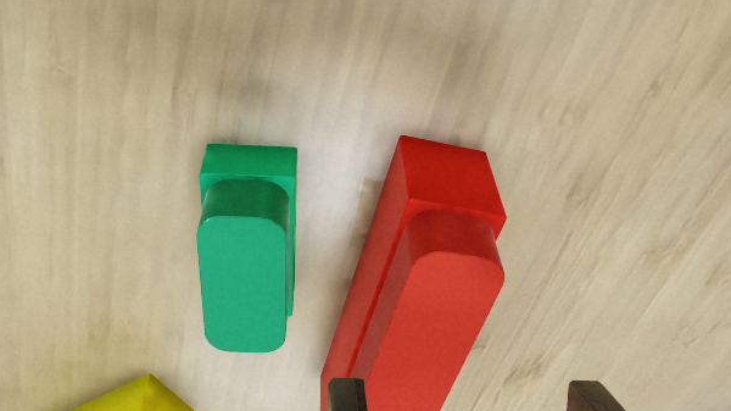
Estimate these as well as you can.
<question>Compute the real length of the green block near x=243, y=225. I need it in cm. Just the number.</question>
<answer>7.2</answer>
<question>The green block near x=243, y=225 is how far from the red block near x=402, y=301? I need it in cm. Just the number.</question>
<answer>5.3</answer>
